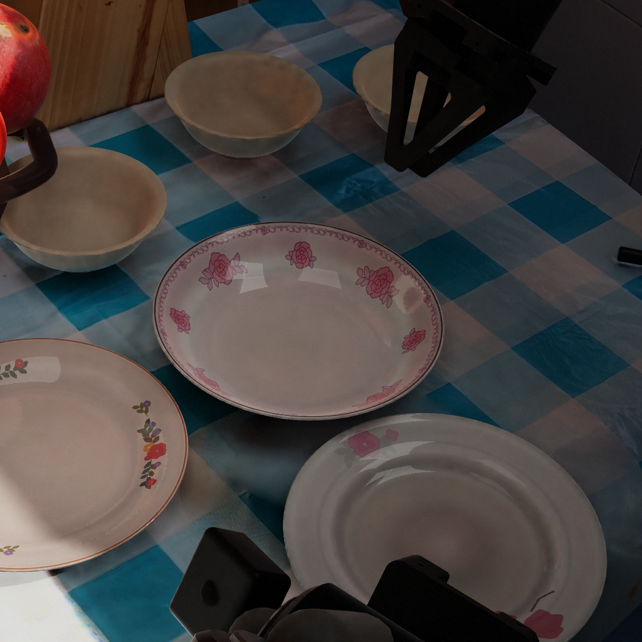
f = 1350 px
The real-world distance between the cream bowl at pixel (263,111) and the point at (339,612) is approximately 67.3 cm.
distance from the white deep plate at pixel (356,302) to the point at (1,432) is roughly 24.3 cm
Of the two, the white deep plate at pixel (356,302) and the cream bowl at pixel (263,111), the one nearest the camera is the white deep plate.
The offset in depth of the point at (414,15) relative to the point at (17,117) is 47.4 cm.
In camera coordinates, the point at (12,77) has a depth of 81.8 cm.
distance from the point at (142,39) to the point at (447,622) is roughly 60.5 cm
